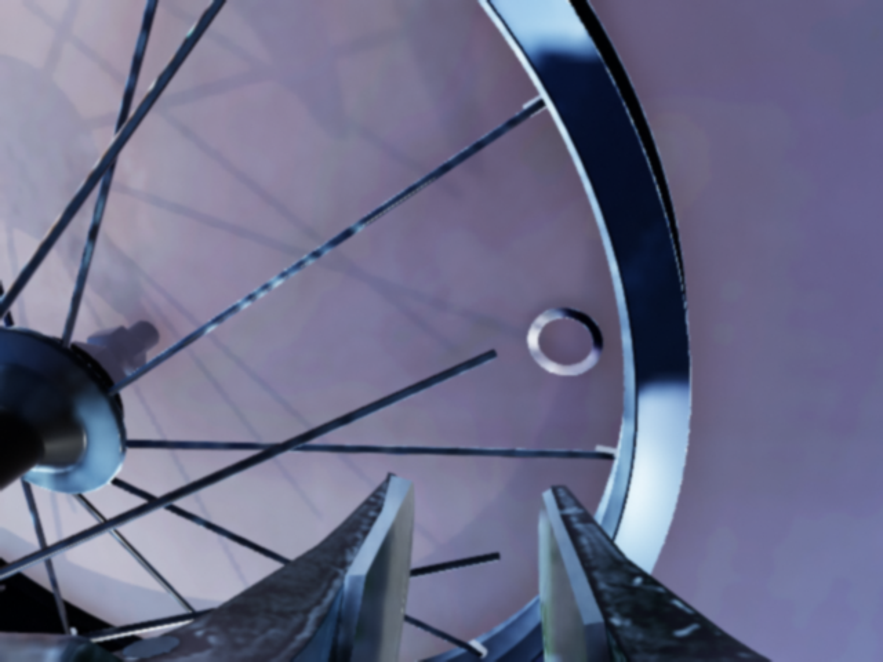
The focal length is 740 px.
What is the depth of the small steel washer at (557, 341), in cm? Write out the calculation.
Real size ≈ 1.8 cm
Edges: (528, 341), (602, 341)
Size in the image = 602 - 528 = 74 px
Depth = focal length * real size / size in the image = 740 * 1.8 / 74 = 18.0 cm
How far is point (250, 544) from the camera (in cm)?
19.2
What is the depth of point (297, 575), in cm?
9.2
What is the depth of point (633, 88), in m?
0.149
